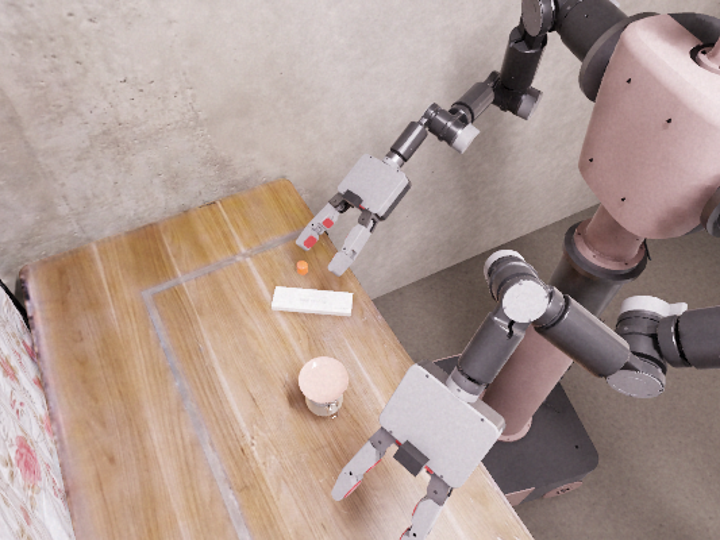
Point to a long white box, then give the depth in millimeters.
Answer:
[284, 297], 1265 millimeters

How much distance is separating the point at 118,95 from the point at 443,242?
1.475 metres

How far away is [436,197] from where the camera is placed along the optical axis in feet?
6.615

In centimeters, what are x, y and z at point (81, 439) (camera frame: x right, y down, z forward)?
(-56.5, 34.4, 105.2)

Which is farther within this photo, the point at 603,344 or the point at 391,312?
the point at 391,312

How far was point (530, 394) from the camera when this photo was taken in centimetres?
148.4

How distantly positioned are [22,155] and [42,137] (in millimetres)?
64

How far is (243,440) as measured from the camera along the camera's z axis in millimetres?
1065

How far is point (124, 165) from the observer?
1.267m

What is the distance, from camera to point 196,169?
4.524ft

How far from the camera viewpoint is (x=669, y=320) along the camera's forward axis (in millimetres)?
741

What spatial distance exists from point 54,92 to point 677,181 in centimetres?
115.5

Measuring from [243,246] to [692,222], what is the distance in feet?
3.237

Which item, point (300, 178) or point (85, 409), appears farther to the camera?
point (300, 178)

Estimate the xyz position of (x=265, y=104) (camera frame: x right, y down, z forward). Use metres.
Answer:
(-0.242, -0.423, 1.341)

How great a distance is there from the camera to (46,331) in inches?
47.28

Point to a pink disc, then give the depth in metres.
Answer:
[326,385], 1.047 metres

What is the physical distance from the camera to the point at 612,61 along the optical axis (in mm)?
868

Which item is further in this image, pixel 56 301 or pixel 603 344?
pixel 56 301
